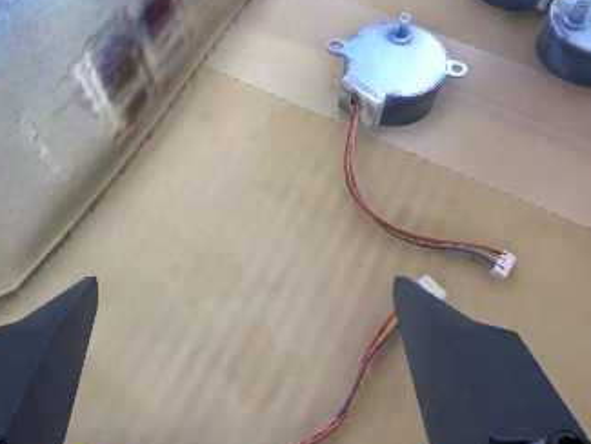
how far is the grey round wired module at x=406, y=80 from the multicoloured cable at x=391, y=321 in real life 8.7 cm.
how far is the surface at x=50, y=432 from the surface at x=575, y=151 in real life 21.3 cm.
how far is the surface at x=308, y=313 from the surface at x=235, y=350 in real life 2.5 cm.
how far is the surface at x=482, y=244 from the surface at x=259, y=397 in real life 8.9 cm.
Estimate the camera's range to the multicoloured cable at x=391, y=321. 21.5 cm.
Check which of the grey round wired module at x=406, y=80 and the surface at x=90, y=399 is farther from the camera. The grey round wired module at x=406, y=80.
